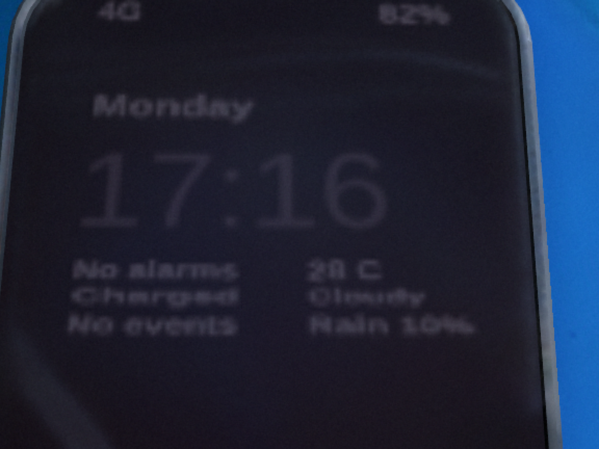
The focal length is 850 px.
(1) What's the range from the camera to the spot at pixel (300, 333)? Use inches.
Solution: About 4.3 in from the camera.
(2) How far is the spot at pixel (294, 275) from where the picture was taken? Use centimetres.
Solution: About 11.2 cm.
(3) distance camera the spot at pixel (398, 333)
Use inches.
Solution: Roughly 4.4 in from the viewpoint.
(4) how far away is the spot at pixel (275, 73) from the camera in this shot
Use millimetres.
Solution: Looks like 120 mm.
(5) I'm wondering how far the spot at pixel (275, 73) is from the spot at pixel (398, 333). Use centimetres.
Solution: Estimated: 4.0 cm.
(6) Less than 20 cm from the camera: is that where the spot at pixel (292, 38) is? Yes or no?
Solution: yes
